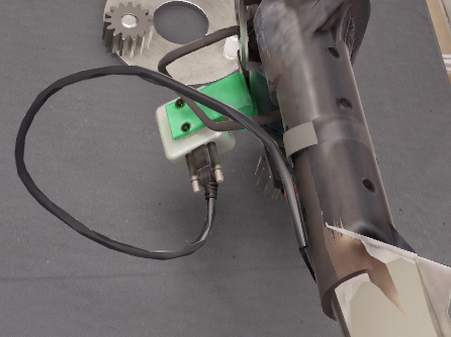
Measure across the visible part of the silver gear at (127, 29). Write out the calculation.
Real span ≈ 4.3 cm
Edges: (125, 52), (131, 3)
Apparent span = sqrt((131 - 125)^2 + (52 - 3)^2) = 49 px
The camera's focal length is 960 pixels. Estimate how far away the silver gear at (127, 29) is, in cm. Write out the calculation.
Distance = focal length * real span / apparent span = 960 * 4.3 / 49 = 84.2 cm
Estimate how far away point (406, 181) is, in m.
0.83
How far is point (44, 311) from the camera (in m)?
0.69
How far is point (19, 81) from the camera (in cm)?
80.0
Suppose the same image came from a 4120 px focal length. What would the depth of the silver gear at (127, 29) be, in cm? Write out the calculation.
Distance = focal length * real span / apparent span = 4120 * 4.3 / 49 = 361.6 cm
